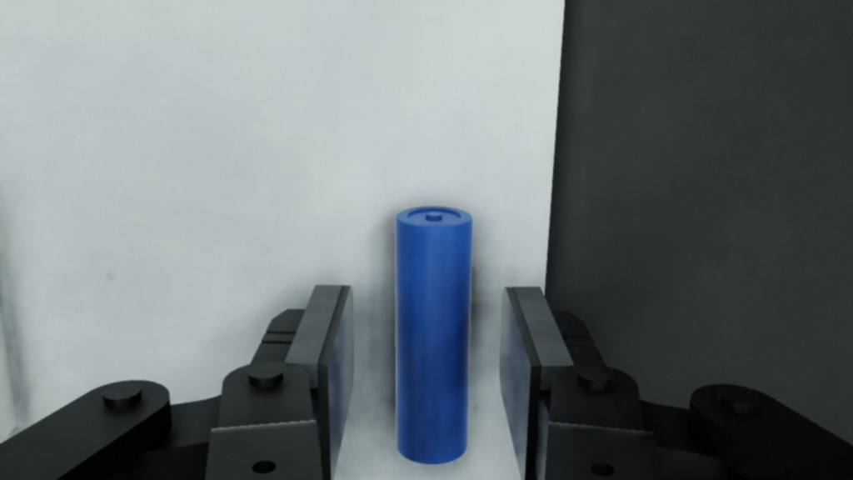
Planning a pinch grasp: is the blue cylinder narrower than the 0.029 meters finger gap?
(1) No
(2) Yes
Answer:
2
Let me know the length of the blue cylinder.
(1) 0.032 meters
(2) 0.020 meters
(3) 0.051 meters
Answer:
3
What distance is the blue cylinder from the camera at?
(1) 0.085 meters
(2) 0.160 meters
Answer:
2
